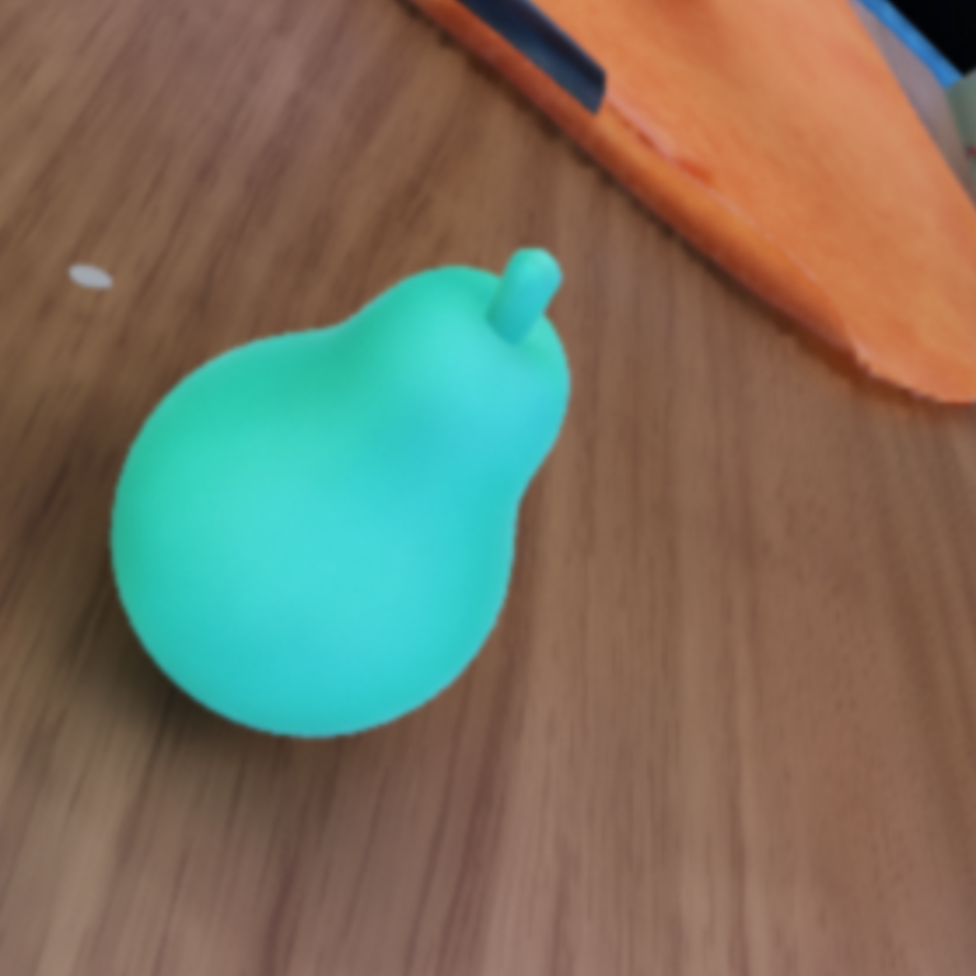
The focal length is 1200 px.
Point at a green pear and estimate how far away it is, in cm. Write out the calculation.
Position in the image: (309, 484)
Edge pixels: (126, 610), (555, 435)
Size in pixels = sqrt((555 - 126)^2 + (610 - 435)^2) = 463 px
Physical size: about 4.4 cm
Distance from the camera = focal length * physical size / size in pixels = 1200 * 4.4 / 463 = 11.4 cm
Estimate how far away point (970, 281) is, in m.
0.386
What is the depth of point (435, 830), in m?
0.138
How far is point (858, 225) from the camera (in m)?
0.344
